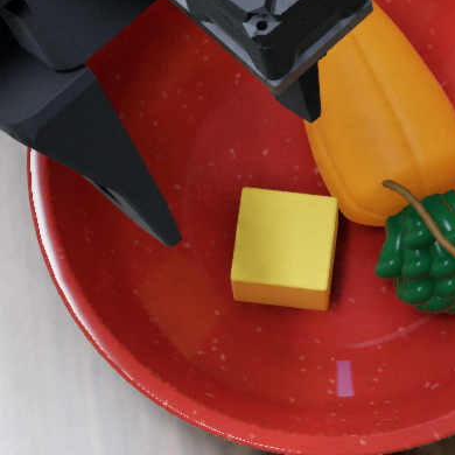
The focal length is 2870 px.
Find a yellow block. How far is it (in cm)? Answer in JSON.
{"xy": [287, 230], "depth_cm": 78.6}
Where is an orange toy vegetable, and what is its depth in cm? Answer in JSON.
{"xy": [443, 240], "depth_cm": 76.7}
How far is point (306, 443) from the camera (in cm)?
74.7
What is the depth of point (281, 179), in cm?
81.7
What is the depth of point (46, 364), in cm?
80.8
